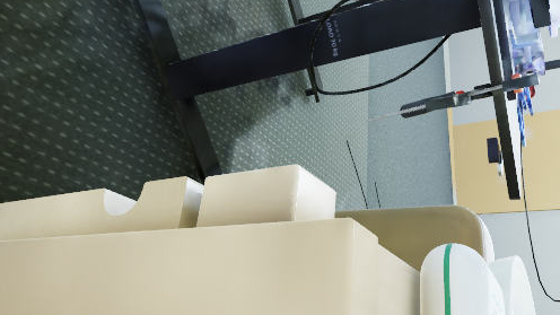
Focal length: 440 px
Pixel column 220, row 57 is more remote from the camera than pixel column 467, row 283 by 30.0 inches.
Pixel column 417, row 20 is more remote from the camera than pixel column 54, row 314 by 22.5 inches.
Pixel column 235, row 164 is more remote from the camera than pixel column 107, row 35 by 13.1 inches.
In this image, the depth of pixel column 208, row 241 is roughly 5.0 inches.
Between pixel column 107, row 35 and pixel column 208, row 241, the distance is 37.0 inches.
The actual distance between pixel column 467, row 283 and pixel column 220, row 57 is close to 32.3 inches.
